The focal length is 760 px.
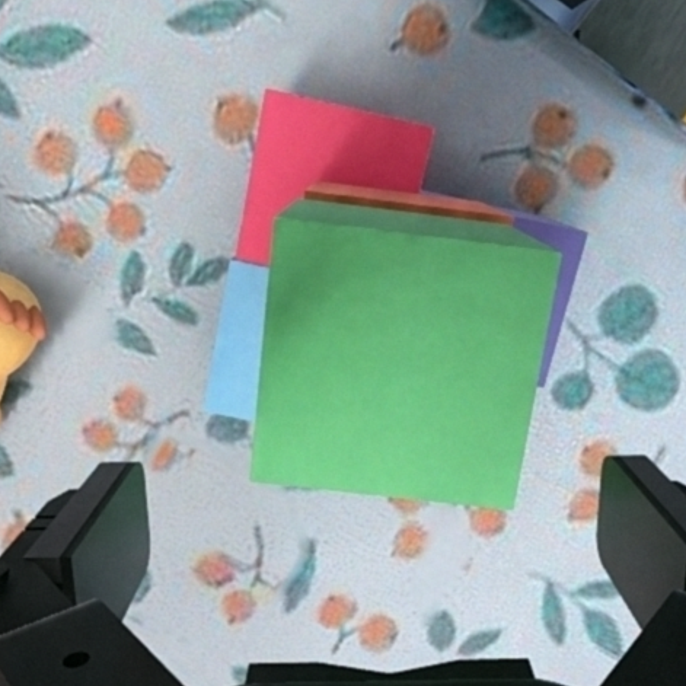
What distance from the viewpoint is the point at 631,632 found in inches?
17.65

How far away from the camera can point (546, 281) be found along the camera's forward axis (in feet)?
0.615

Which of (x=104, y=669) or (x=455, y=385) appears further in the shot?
(x=455, y=385)

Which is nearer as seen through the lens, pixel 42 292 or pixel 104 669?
pixel 104 669

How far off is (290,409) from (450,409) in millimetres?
41

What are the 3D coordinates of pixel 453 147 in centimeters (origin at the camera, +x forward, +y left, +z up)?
(38.2, -5.6, 9.8)

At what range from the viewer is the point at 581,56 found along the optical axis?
0.370 metres

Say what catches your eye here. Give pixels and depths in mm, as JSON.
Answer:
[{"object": "green cube", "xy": [345, 399], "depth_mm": 196}, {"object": "orange cube", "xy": [460, 210], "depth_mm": 252}]

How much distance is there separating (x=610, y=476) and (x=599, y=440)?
29.9 cm

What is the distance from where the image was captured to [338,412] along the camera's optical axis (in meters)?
0.197

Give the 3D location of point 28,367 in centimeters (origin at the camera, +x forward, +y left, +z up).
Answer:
(41.4, 16.8, -1.3)

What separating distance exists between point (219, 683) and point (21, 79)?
0.353m

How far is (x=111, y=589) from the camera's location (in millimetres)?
123

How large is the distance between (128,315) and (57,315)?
37mm

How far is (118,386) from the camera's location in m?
0.416

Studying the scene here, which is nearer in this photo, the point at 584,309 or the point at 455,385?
the point at 455,385

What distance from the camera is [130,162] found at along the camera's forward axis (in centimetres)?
38.6

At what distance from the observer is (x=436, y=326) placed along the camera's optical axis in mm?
191
